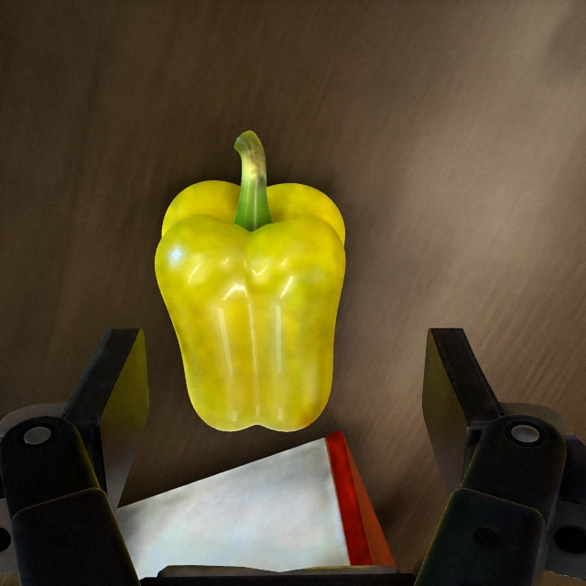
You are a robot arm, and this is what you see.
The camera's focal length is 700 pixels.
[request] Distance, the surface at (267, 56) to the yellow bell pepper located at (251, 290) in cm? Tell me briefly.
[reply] The distance is about 6.2 centimetres.
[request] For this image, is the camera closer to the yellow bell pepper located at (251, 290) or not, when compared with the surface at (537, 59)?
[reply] Yes.
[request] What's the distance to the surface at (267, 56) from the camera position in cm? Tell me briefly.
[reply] The surface at (267, 56) sits about 17.3 centimetres away.
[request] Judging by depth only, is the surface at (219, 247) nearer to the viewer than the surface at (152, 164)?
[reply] Yes.
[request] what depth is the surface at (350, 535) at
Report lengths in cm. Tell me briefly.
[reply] It's roughly 17.1 centimetres from the lens.
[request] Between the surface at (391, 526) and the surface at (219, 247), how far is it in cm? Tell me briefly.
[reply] About 13.1 centimetres, straight-line.
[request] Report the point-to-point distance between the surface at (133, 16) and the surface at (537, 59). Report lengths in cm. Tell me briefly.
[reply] Just about 9.9 centimetres.
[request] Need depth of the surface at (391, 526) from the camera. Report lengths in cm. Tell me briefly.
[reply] The surface at (391, 526) sits about 23.4 centimetres away.
